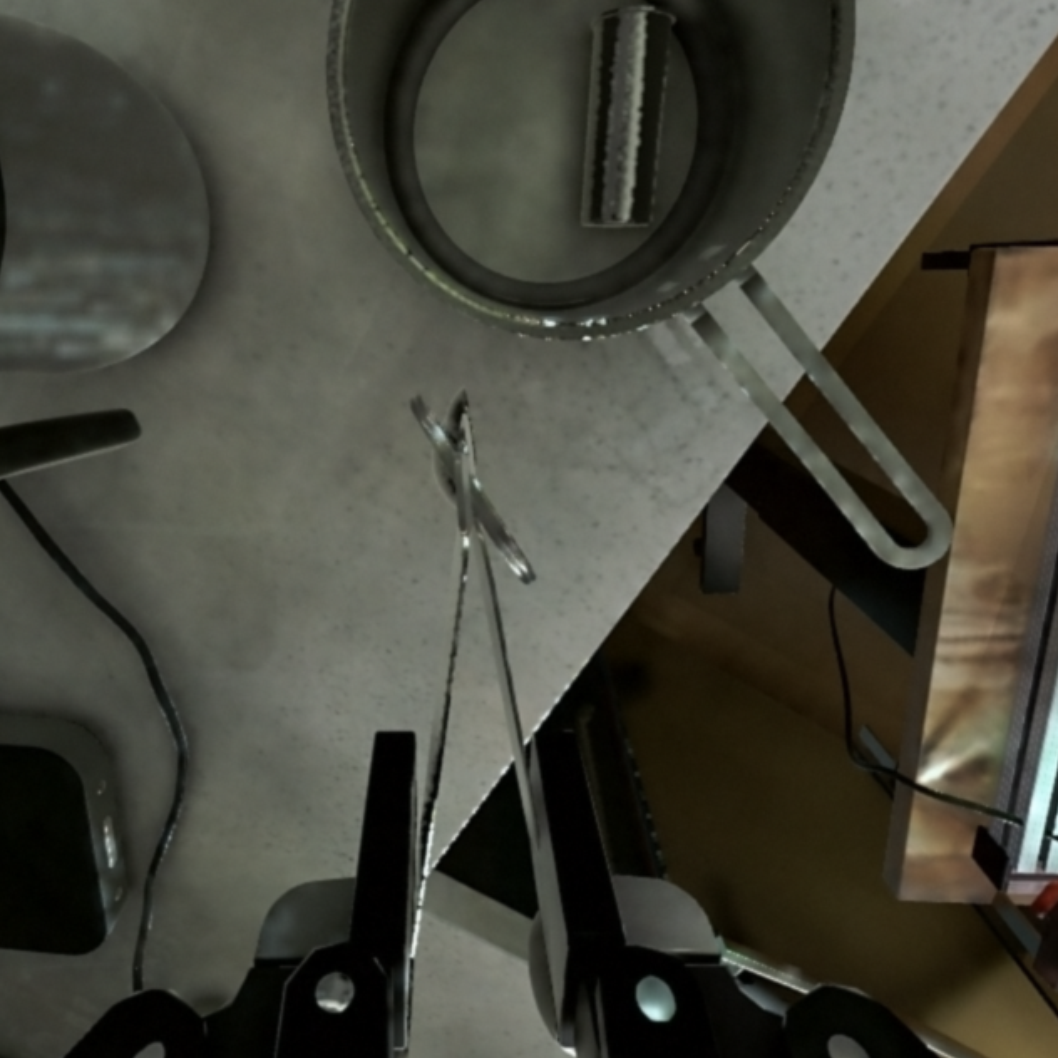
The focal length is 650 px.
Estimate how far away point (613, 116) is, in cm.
27.8
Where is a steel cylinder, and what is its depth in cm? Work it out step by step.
Position in the image: (640, 64)
Opposite edges: (587, 114), (662, 118)
Size in the image = √((662 − 587)² + (118 − 114)²) = 75 px
Actual size ≈ 3.2 cm
Distance from the camera = focal length × actual size ÷ size in the image = 650 × 3.2 ÷ 75 = 27.7 cm
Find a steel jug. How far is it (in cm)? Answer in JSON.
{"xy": [118, 196], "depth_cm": 26.0}
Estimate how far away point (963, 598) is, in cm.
54.4
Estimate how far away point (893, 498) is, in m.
0.742
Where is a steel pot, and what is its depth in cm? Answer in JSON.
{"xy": [432, 29], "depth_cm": 30.0}
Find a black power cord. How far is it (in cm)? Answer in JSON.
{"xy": [146, 653], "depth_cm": 39.5}
